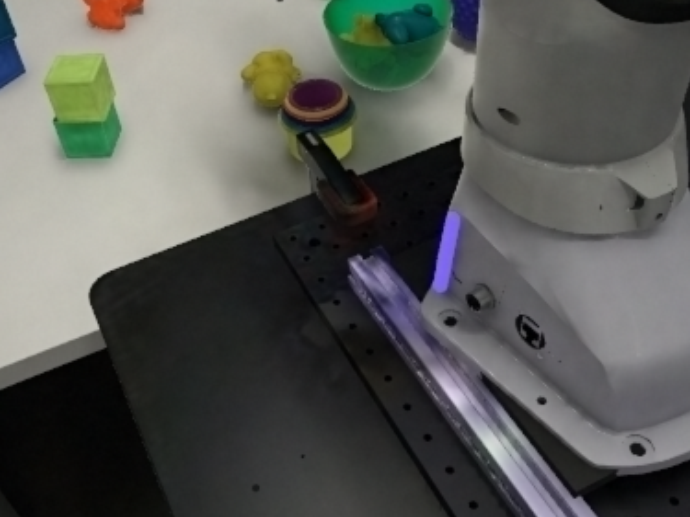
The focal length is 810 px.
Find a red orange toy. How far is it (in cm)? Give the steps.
Pixel: (103, 13)
Endpoints: (90, 6), (139, 6)
Size in the image = 139 − 90 = 49 px
Actual size ≈ 7.0 cm
Depth = focal length × actual size / size in the image = 810 × 7.0 / 49 = 115.7 cm
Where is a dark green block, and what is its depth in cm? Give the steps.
Pixel: (102, 142)
Endpoints: (60, 143), (121, 126)
Size in the image = √((121 − 60)² + (143 − 126)²) = 63 px
Actual size ≈ 7.2 cm
Depth = focal length × actual size / size in the image = 810 × 7.2 / 63 = 92.6 cm
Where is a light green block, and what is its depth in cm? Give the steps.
Pixel: (76, 100)
Endpoints: (46, 91), (113, 85)
Size in the image = √((113 − 46)² + (91 − 85)²) = 67 px
Actual size ≈ 7.6 cm
Depth = focal length × actual size / size in the image = 810 × 7.6 / 67 = 91.9 cm
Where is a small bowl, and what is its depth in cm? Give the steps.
Pixel: (315, 92)
Endpoints: (287, 95), (342, 95)
Size in the image = 342 − 287 = 55 px
Actual size ≈ 5.8 cm
Depth = focal length × actual size / size in the image = 810 × 5.8 / 55 = 85.4 cm
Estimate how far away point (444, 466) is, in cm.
48.8
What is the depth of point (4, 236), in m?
0.845
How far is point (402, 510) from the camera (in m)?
0.484
